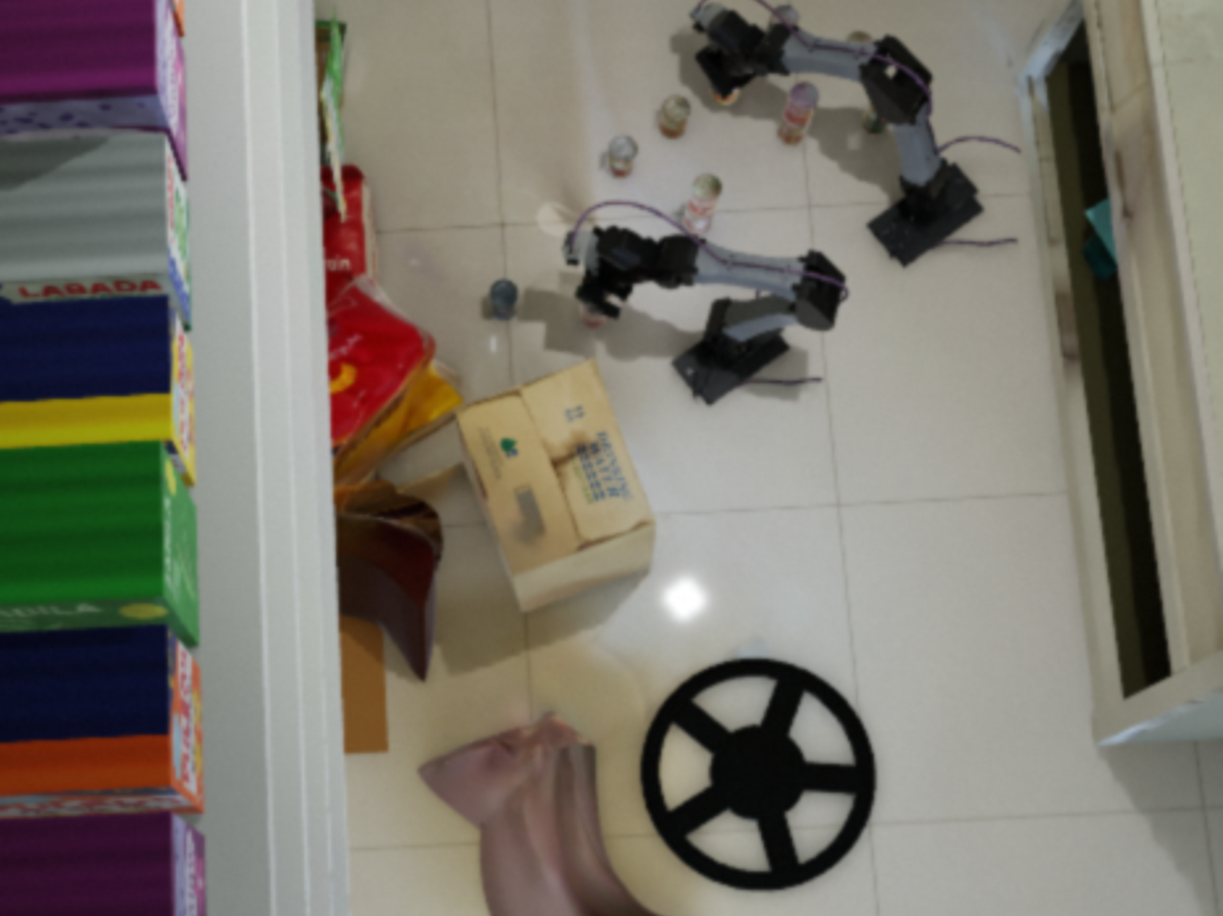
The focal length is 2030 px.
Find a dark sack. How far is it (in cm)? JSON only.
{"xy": [400, 581], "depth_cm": 348.4}
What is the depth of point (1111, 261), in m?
3.628
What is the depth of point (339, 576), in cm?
357.2
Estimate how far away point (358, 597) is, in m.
3.618
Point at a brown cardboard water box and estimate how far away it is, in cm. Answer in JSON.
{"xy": [518, 444], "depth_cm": 338.5}
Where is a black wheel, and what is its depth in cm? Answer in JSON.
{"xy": [741, 778], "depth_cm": 359.1}
